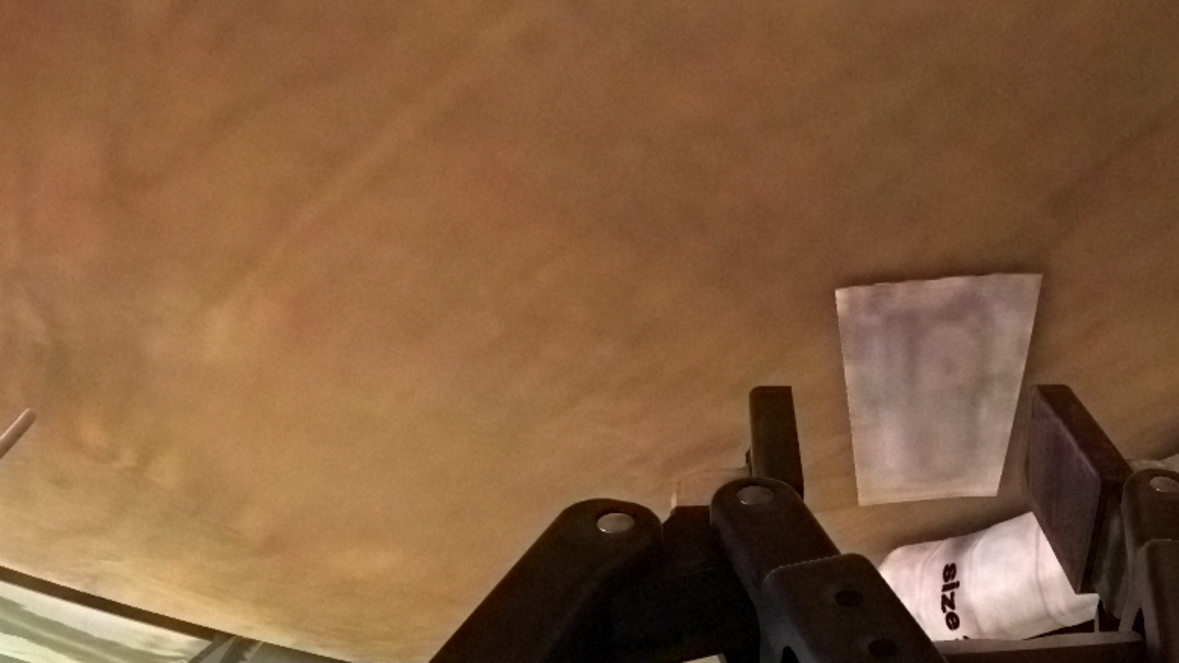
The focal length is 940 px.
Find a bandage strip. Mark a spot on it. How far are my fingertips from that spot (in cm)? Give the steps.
Where the fingertips would meet: at (907, 426), depth ~ 17.0 cm
Bandage strip: at (937, 339), depth ~ 17.0 cm
Forward = object depth - fingertip depth = 17.0 - 17.0 = 0.0 cm
Right of the fingertips ~ 0.6 cm
Down from the fingertips ~ -1.6 cm
Distance = sqrt(forward**2 + right**2 + down**2) = sqrt(0.0**2 + 0.6**2 + (-1.6)**2) = 1.7 cm
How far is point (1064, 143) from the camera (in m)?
0.13
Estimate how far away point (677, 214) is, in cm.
14.3
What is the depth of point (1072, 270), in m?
0.15
